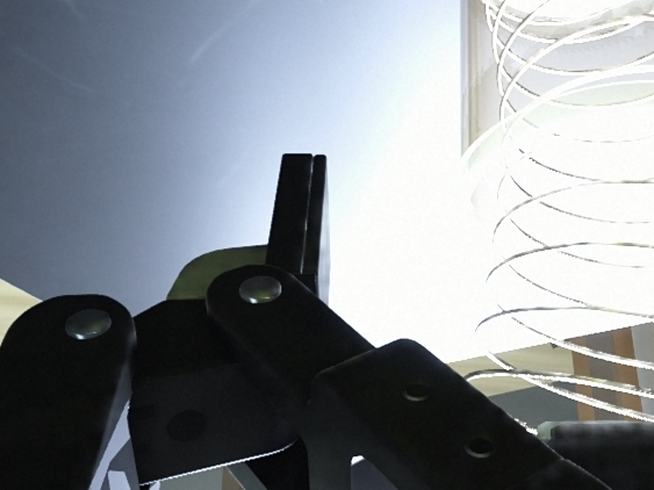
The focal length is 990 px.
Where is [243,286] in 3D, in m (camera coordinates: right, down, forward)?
(-0.010, 0.005, 0.116)

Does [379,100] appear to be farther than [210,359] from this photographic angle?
Yes

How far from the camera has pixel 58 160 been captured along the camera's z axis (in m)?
0.275

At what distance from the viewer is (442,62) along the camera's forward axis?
0.765 feet

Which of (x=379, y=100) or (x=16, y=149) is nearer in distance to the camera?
(x=379, y=100)

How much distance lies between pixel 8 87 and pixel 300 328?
0.163 meters

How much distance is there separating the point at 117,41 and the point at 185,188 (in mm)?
63

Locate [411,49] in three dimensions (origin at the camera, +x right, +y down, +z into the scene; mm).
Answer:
(20, -46, 230)

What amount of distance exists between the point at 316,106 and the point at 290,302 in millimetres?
142

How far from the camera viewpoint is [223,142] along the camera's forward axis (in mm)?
265

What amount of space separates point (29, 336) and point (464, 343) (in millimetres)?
281

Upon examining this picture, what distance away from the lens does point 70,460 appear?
9.3 centimetres

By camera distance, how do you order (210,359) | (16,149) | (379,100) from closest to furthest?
(210,359) < (379,100) < (16,149)

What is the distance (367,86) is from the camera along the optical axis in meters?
0.242

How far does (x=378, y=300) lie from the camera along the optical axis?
0.345 metres

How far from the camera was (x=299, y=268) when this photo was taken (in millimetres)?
124

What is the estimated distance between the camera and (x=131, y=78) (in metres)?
0.243

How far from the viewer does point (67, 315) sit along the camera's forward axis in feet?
0.371

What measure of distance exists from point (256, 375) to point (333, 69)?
140mm

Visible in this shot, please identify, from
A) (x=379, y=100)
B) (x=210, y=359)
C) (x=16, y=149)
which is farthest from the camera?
(x=16, y=149)

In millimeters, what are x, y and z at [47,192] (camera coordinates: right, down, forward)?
(-79, -15, 289)
